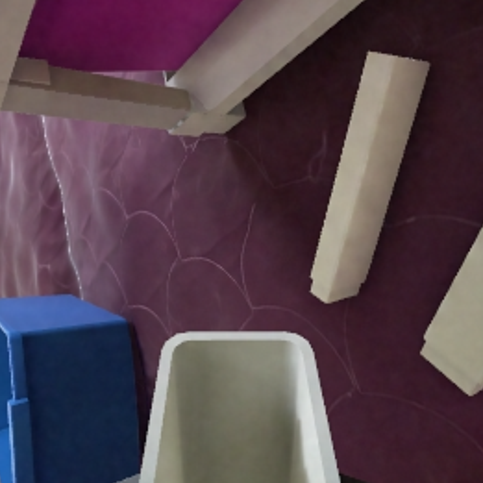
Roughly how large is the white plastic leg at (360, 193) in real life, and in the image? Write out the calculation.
True span ≈ 16.0 cm
Opposite edges: (329, 303), (399, 57)
Apparent span = √((399 - 329)² + (303 - 57)²) = 256 px
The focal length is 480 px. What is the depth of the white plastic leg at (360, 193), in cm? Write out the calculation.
Distance = focal length × true span / apparent span = 480 × 16.0 / 256 = 30.0 cm
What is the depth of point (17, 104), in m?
0.323
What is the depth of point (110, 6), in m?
0.298
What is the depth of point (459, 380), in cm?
26.3
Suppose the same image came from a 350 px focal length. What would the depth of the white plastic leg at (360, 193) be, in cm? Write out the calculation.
Distance = focal length × true span / apparent span = 350 × 16.0 / 256 = 21.9 cm
